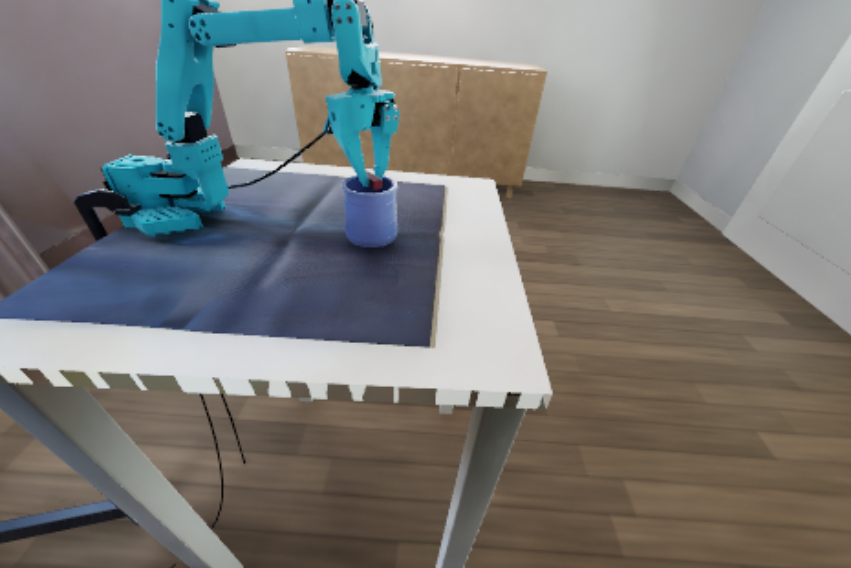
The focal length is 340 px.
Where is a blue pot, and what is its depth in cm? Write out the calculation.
Location: (379, 209)
Endpoints: (344, 211), (396, 211)
Span in the image = 396 - 344 = 52 px
Actual span ≈ 6.3 cm
Distance from the camera = focal length * actual span / span in the image = 340 * 6.3 / 52 = 41.2 cm
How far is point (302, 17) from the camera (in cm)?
30.6
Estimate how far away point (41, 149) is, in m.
1.397
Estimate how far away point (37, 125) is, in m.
1.378
